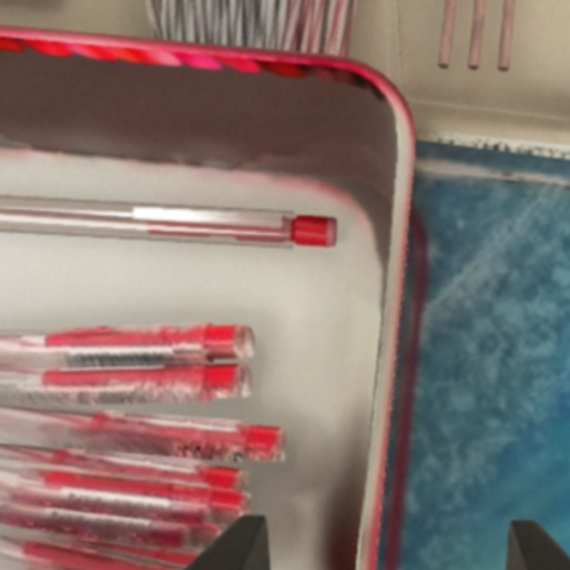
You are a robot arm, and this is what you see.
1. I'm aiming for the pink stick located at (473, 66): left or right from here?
right
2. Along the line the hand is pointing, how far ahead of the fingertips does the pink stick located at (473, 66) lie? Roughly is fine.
18 centimeters
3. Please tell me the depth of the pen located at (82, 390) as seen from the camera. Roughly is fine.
24 centimeters
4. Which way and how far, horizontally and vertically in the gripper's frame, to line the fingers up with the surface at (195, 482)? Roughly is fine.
5 centimeters to the left, 6 centimeters down
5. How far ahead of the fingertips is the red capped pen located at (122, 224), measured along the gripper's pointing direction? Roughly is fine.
14 centimeters
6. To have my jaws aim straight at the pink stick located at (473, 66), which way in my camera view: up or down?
up
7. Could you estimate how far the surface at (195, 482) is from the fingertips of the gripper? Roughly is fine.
12 centimeters
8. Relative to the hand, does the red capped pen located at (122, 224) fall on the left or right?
left
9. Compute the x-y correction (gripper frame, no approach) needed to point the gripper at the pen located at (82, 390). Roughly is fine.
8 centimeters to the left, 5 centimeters down
